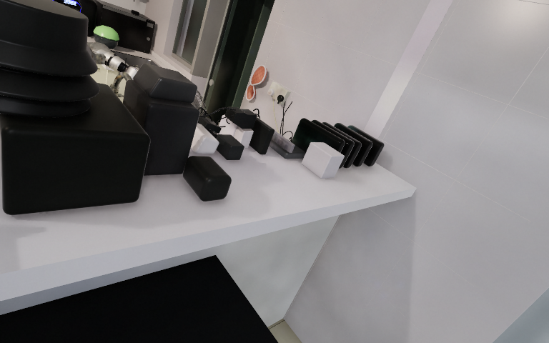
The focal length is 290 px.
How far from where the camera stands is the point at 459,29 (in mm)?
1045

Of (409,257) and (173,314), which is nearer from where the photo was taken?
(173,314)

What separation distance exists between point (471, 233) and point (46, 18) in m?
1.258

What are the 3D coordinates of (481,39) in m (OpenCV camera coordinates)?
(0.711, -0.453, 1.001)

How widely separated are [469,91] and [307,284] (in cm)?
116.5

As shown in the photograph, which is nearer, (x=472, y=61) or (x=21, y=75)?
(x=21, y=75)

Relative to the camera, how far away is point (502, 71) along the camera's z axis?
964mm

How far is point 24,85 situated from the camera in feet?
1.097

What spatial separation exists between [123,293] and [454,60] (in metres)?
1.290

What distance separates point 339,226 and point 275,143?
68.0 centimetres

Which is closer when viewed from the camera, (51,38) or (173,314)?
(51,38)

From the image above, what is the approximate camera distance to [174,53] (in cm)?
275.2

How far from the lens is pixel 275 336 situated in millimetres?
1601

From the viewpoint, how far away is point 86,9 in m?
2.437

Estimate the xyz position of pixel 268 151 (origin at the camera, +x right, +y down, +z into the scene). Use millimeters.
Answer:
(-19, -62, 918)

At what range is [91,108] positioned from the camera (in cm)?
43.8

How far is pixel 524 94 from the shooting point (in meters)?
0.927
